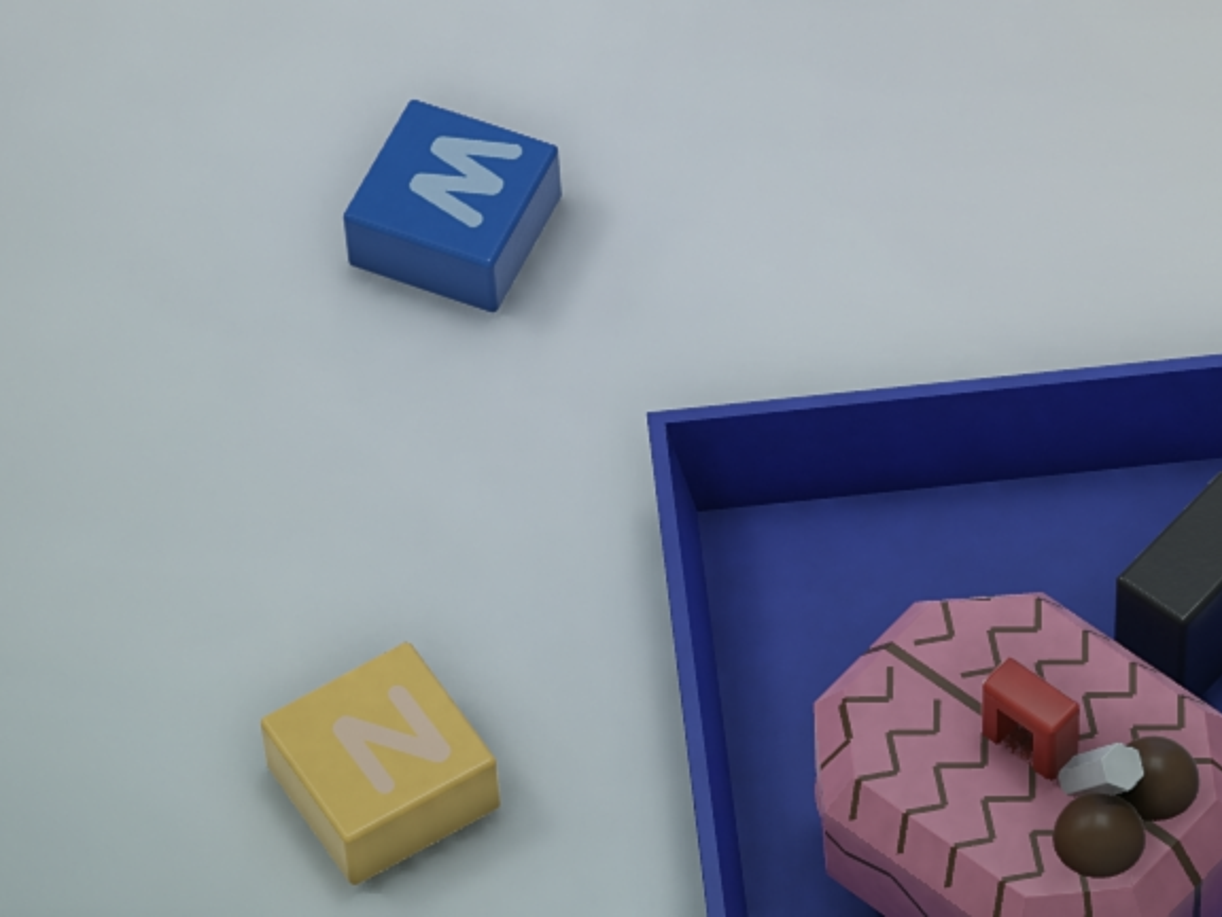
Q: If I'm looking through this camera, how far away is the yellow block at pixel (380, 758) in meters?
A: 1.097
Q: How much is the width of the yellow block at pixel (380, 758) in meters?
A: 0.032
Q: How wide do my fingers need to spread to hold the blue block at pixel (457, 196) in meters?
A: 0.033
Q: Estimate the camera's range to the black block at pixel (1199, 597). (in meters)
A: 1.090
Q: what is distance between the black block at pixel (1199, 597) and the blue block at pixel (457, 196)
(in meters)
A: 0.163
